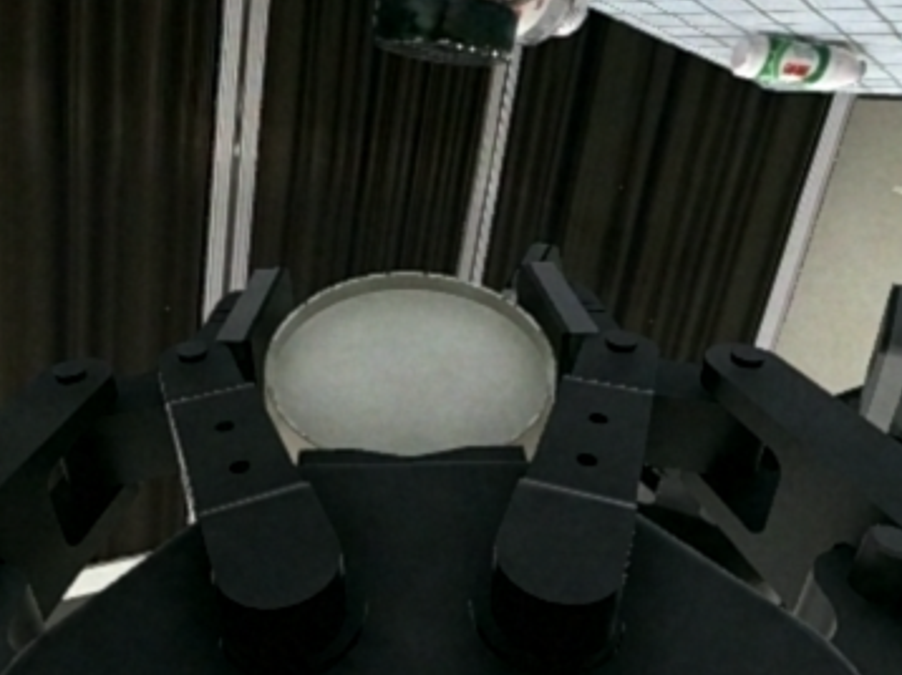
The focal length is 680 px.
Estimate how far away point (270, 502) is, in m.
0.071
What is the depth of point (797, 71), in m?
0.614
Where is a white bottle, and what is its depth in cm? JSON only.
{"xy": [779, 54], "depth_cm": 60.5}
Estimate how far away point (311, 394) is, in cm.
12.1
